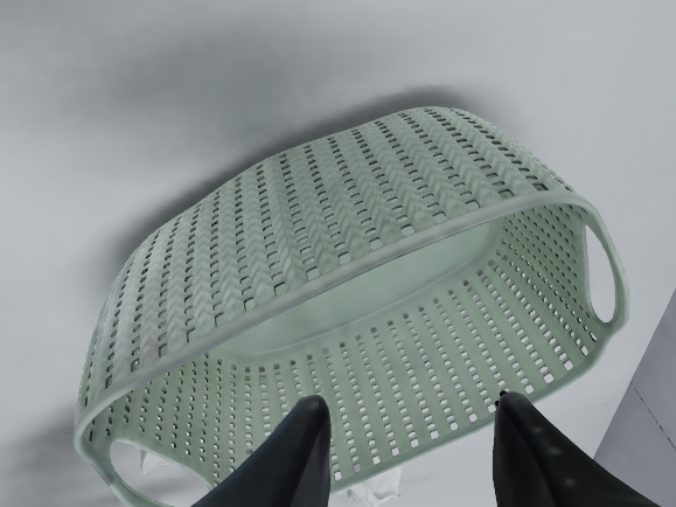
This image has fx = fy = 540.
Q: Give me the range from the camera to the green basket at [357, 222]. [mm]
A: It's 183 mm away.
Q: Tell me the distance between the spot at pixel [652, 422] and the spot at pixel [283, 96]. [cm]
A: That's roughly 49.0 cm.
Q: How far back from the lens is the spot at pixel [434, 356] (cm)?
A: Somewhere near 31.0 cm.
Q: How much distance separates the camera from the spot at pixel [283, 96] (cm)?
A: 23.0 cm or so.
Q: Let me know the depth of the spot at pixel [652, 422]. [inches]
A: 19.9 in from the camera.
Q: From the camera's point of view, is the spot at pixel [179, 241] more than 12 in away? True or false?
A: False
